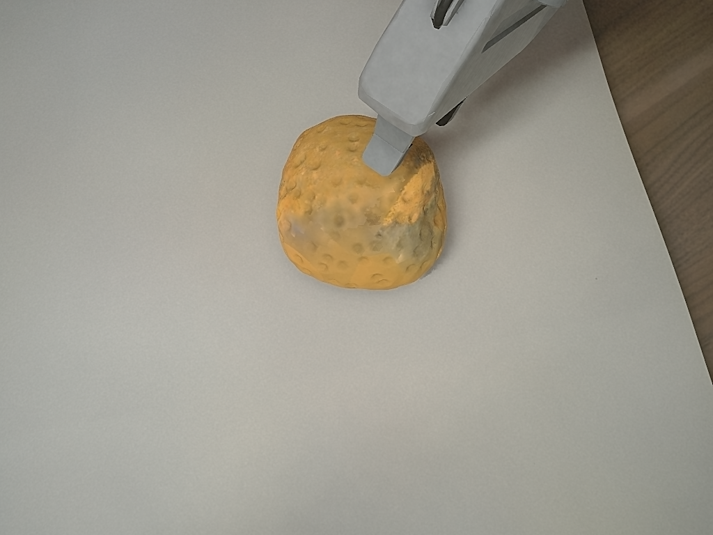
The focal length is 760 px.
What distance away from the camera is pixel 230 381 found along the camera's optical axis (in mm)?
495

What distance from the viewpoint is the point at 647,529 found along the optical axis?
45.3 centimetres

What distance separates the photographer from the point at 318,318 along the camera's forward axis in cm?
50.5

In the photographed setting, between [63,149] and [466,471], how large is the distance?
0.361 metres

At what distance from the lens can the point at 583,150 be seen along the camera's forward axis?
53.2 centimetres

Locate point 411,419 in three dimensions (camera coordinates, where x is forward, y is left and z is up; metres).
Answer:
(0.482, -0.035, -0.097)

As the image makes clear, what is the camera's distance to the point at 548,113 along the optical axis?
543mm

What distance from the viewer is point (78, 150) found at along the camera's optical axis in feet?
1.807

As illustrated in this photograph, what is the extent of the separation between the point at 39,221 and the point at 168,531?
0.764ft

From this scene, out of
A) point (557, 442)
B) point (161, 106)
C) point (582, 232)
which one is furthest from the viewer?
point (161, 106)

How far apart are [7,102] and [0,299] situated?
6.03 inches

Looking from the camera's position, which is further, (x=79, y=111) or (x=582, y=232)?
(x=79, y=111)

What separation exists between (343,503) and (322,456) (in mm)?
31

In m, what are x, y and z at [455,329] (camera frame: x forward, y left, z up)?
(0.498, -0.065, -0.041)

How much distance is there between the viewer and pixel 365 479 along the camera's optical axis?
47.1 cm

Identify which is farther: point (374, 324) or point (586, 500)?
point (374, 324)

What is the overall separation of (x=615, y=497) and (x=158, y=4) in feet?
1.565

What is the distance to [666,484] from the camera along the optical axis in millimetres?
461

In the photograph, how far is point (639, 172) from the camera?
0.539 meters

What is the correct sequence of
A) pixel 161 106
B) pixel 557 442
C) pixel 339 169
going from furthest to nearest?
pixel 161 106 > pixel 557 442 > pixel 339 169

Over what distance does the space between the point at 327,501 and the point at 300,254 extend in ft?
0.500

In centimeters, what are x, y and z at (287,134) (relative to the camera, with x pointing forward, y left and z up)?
(54.7, 5.0, 9.5)

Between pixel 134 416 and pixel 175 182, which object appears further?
pixel 175 182
